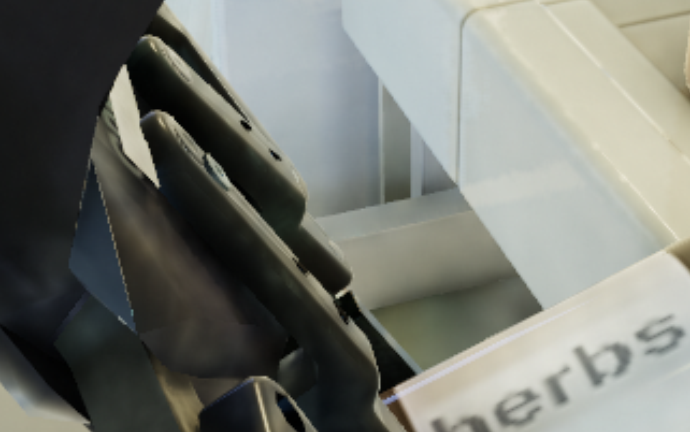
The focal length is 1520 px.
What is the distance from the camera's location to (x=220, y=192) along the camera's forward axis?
0.189 meters

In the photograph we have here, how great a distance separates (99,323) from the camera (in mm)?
170

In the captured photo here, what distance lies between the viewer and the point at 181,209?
18.8cm

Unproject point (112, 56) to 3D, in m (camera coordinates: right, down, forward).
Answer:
(-0.024, -0.016, 0.159)

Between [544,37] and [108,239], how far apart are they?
0.837 feet

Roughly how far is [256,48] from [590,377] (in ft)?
0.998

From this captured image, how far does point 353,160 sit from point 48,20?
0.417 metres

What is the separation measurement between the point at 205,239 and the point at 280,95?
355 mm

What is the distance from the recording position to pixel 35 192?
15.8 cm

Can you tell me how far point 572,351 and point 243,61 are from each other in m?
0.301

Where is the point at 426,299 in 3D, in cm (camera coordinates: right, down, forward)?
(3.0, 3.1, 55.8)

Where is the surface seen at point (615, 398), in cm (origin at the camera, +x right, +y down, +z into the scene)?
(4.3, 2.9, 24.2)

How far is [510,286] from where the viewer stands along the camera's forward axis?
563mm

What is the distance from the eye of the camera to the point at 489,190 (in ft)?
1.384

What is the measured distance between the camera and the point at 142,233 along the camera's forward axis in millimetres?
171

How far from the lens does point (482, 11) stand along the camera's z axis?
414 mm

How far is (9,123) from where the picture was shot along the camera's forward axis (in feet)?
0.505
